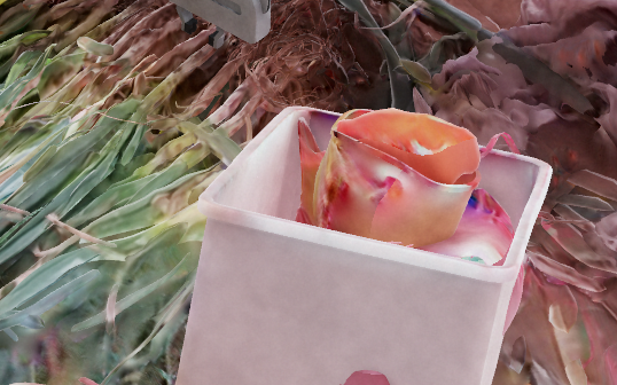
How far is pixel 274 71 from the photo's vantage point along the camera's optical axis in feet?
9.683

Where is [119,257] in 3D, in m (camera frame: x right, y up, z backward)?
(-0.240, -0.083, -2.706)

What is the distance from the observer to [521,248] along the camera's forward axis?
230.5 cm

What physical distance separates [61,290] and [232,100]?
16.60 inches

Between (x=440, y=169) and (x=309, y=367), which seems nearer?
(x=309, y=367)

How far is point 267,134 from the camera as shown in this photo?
2.568 m

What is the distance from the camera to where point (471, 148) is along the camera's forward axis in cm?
261.0

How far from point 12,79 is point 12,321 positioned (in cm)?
47.3

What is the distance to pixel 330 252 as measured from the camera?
2255mm

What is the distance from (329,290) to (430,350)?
126 mm

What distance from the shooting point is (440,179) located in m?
2.571

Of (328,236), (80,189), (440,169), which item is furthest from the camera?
(80,189)

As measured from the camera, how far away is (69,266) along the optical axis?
105.49 inches

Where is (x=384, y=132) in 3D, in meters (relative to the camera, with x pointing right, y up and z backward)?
(0.094, 0.074, -2.590)

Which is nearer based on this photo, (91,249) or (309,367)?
(309,367)

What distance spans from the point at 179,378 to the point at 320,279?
20.3 centimetres

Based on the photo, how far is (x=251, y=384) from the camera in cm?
231.0
